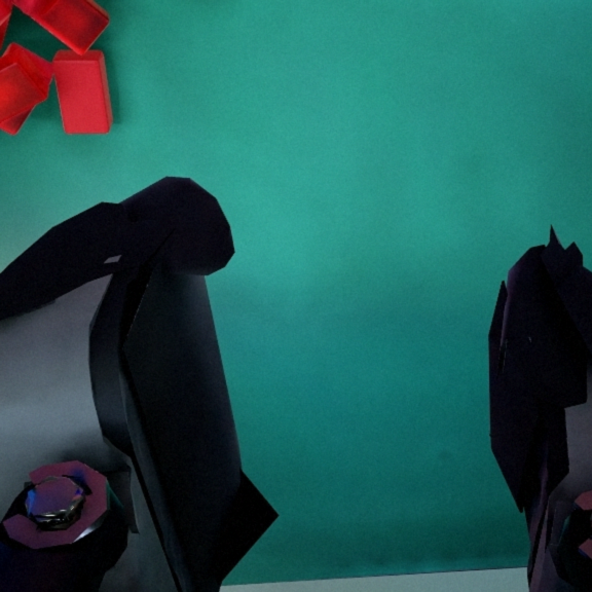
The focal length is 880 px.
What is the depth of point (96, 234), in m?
0.093
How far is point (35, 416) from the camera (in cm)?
8.2
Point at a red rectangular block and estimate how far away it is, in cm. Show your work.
Position in the image: (95, 113)
Opposite edges: (57, 95), (107, 88)
Size in the image = √((107 - 57)² + (95 - 88)²) = 50 px
True size ≈ 1.3 cm
Depth = focal length × true size / size in the image = 880 × 1.3 / 50 = 22.9 cm
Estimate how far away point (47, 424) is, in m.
0.082
